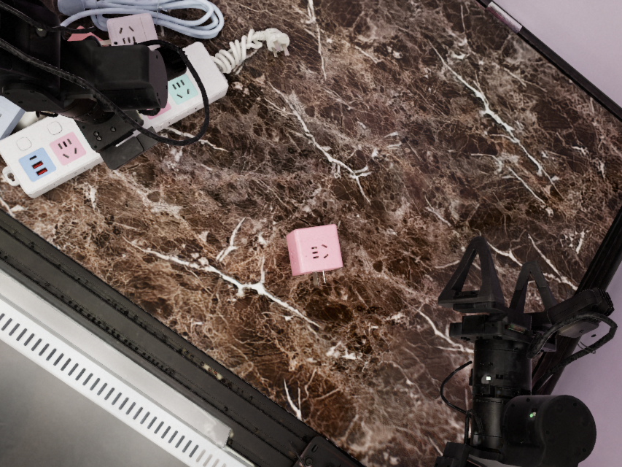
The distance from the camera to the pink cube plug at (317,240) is 821 mm.
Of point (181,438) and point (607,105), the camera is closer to point (181,438).
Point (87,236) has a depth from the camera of 808 mm.
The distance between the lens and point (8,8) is 495 mm.
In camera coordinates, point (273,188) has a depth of 878 mm.
